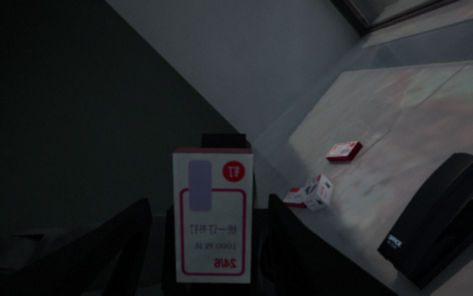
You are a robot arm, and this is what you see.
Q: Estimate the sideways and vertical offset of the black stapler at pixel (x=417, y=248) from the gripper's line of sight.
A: 17.2 cm right, 10.8 cm down
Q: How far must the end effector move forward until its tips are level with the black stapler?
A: 6.3 cm
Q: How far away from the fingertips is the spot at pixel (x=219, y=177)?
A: 1.4 cm
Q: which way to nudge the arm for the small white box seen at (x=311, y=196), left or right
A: right
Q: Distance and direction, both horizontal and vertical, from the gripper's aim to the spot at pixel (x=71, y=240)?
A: 24.2 cm left, 24.5 cm down
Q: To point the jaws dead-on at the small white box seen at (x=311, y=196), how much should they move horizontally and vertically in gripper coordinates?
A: 13.8 cm right, 20.9 cm down
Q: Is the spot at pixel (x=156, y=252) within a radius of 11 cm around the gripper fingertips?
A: no
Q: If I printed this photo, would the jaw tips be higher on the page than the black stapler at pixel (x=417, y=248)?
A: yes
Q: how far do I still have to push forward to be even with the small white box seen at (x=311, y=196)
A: 24.8 cm
